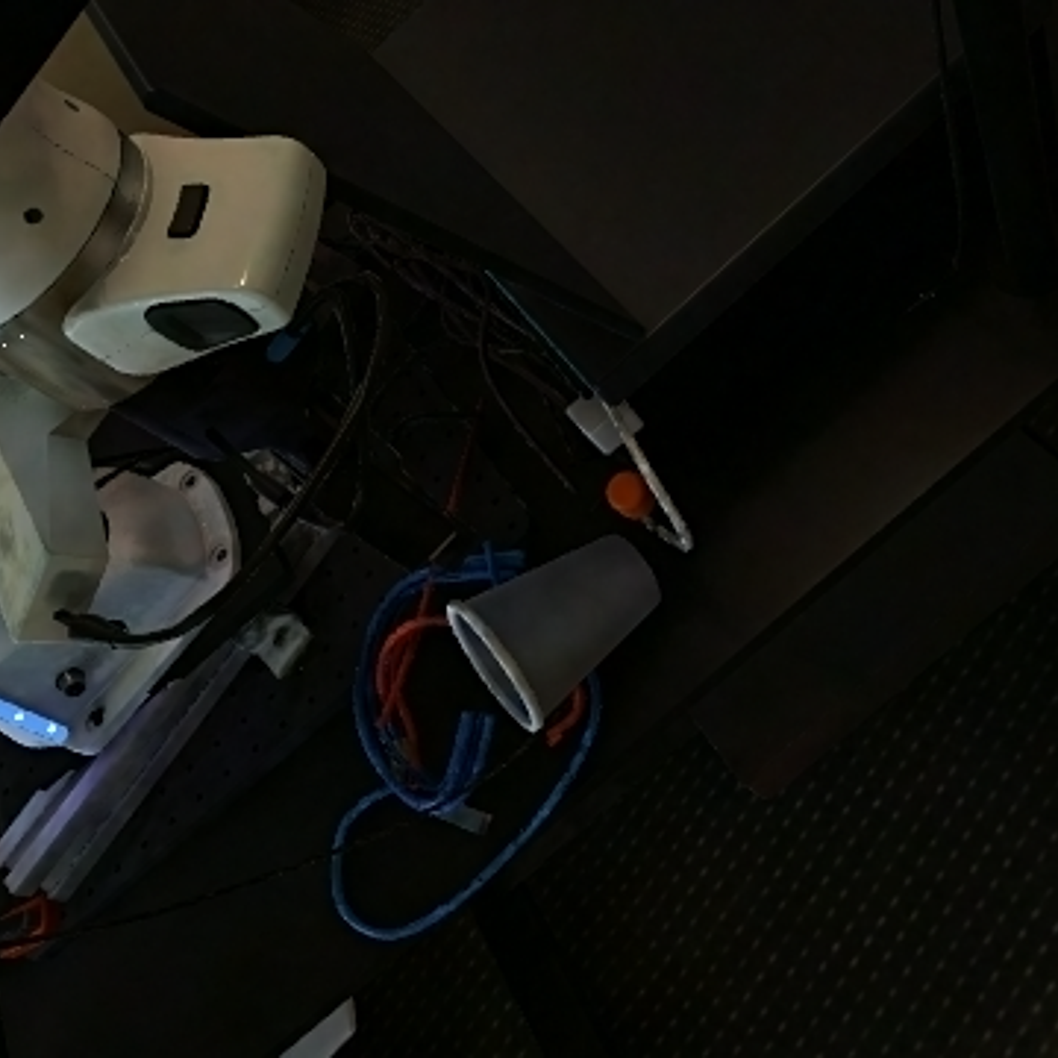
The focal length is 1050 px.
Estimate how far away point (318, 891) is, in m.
0.645
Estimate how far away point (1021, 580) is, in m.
1.118
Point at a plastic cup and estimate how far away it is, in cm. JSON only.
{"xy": [586, 601], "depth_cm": 57.2}
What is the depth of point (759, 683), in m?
1.123
